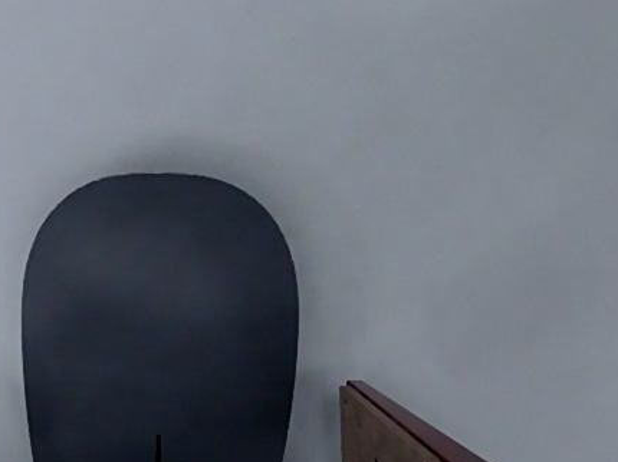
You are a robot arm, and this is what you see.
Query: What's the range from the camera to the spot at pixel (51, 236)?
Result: 4.6 inches
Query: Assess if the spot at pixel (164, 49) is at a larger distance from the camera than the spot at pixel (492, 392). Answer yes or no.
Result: no
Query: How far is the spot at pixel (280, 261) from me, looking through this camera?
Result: 5.2 inches
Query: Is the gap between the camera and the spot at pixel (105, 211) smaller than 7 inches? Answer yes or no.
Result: yes
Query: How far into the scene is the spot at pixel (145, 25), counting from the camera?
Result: 5.2 inches
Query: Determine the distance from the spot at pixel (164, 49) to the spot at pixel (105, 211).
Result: 1.8 inches
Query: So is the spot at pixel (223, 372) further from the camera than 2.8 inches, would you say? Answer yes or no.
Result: yes
